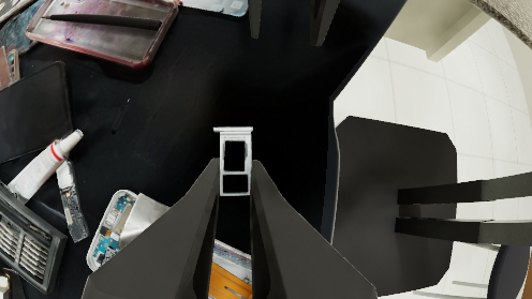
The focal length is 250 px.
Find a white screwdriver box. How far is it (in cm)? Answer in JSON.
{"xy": [0, 284], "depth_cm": 13.0}
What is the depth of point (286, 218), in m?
0.063
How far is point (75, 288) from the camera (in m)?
0.155
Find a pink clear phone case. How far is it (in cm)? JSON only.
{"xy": [105, 46], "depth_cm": 20.2}
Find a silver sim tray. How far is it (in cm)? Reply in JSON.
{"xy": [240, 132], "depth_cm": 11.8}
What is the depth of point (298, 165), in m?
0.184
